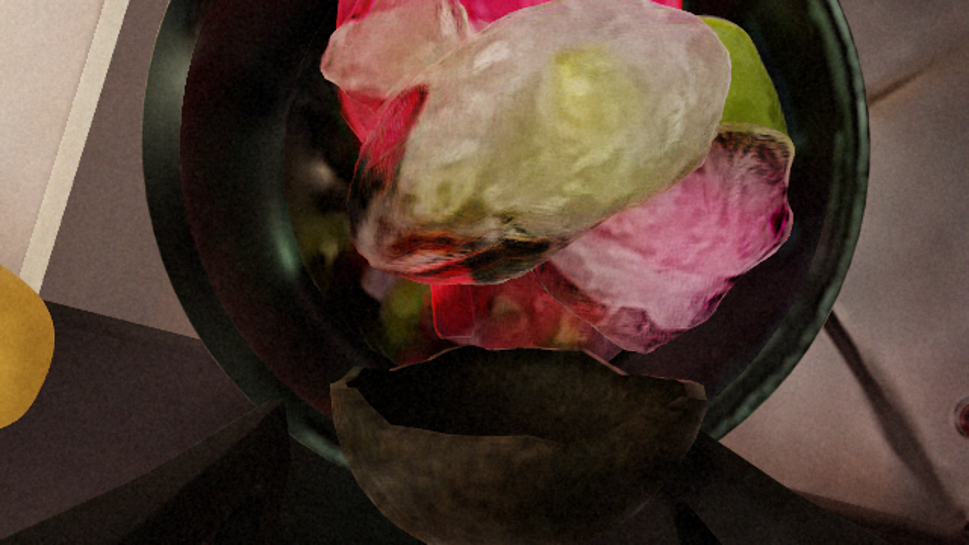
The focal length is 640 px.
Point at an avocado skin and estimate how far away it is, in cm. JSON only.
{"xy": [461, 442], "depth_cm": 7.7}
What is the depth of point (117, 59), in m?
0.344
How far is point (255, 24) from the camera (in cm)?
23.8
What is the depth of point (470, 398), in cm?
14.2
